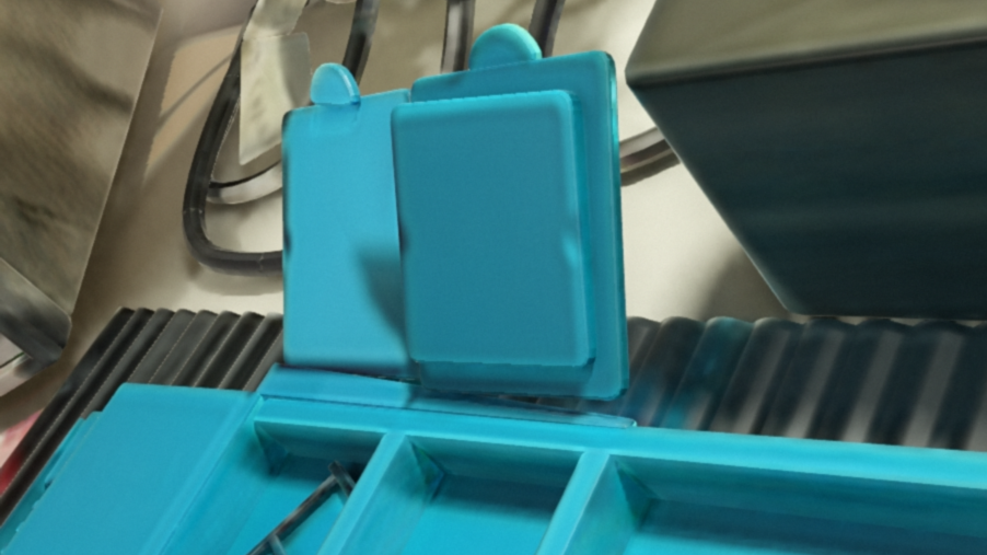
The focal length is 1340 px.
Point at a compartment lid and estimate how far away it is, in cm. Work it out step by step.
Position in the image: (529, 224)
Edge pixels: (500, 25), (516, 396)
Size in the image = √((516 - 500)² + (396 - 25)²) = 371 px
Actual size ≈ 5.6 cm
Distance = focal length × actual size / size in the image = 1340 × 5.6 / 371 = 20.2 cm
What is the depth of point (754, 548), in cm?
17.4
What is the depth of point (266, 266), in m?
0.296
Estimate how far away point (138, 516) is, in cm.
23.6
